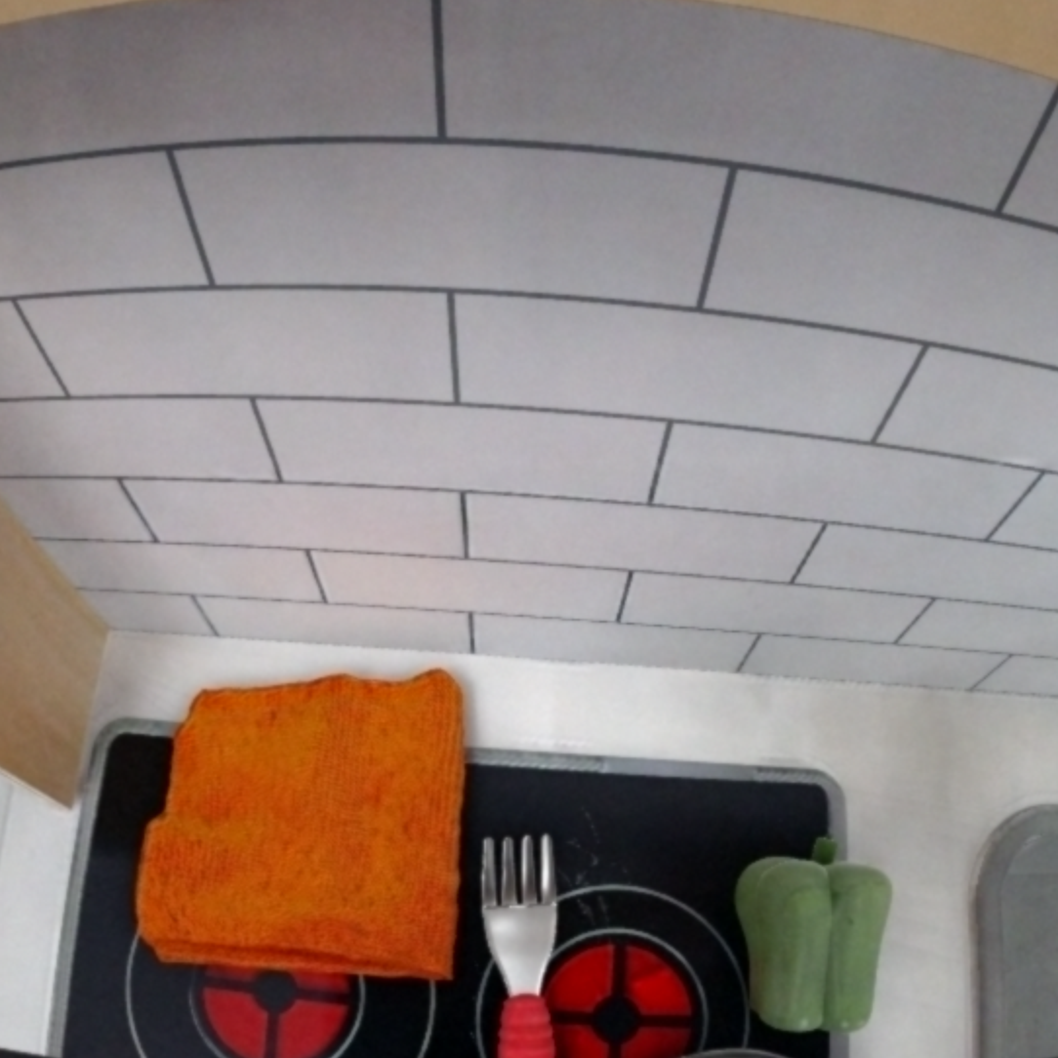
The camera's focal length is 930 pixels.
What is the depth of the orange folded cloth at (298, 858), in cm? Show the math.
Actual size ≈ 10.1 cm
Opposite edges: (293, 970), (307, 681)
Apparent size = √((307 − 293)² + (970 − 681)²) = 289 px
Distance = focal length × actual size / apparent size = 930 × 10.1 / 289 = 32.5 cm
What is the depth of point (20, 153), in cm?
13.4
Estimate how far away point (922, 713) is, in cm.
34.2
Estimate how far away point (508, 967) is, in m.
0.293
